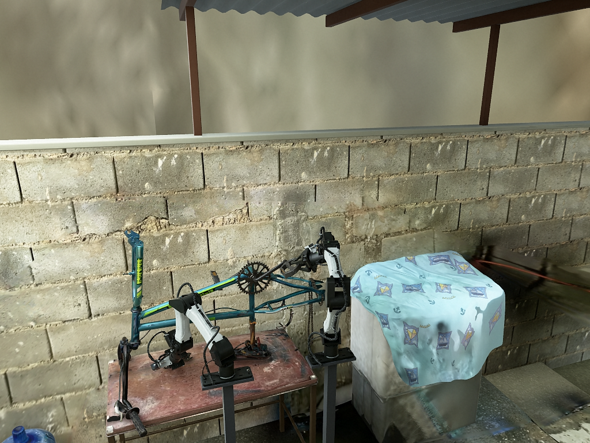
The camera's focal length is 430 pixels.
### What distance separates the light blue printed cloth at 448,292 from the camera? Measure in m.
Approximately 2.46 m.

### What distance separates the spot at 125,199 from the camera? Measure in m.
Approximately 2.12 m.

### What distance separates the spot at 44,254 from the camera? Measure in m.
Approximately 2.07 m.

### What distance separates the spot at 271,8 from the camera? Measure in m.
Approximately 2.50 m.

